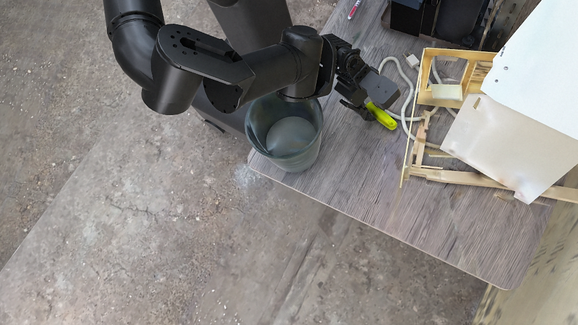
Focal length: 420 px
more distant of point (x=300, y=291) / the yellow-green screwdriver seen at (x=387, y=118):
Point (x=300, y=291)
camera proximity the white power cord seen at (x=407, y=101) vs point (x=94, y=91):
The white power cord seen at (x=407, y=101)
point (x=495, y=274) z distance from camera:
86.9 centimetres
camera range to point (x=167, y=301):
167.9 centimetres
the white power cord seen at (x=407, y=101) to the yellow-green screwdriver seen at (x=387, y=118) straight line:
7.3 centimetres
range to point (x=507, y=9):
87.0 centimetres
nearer the camera, point (x=406, y=14) or point (x=323, y=45):
Point (x=323, y=45)
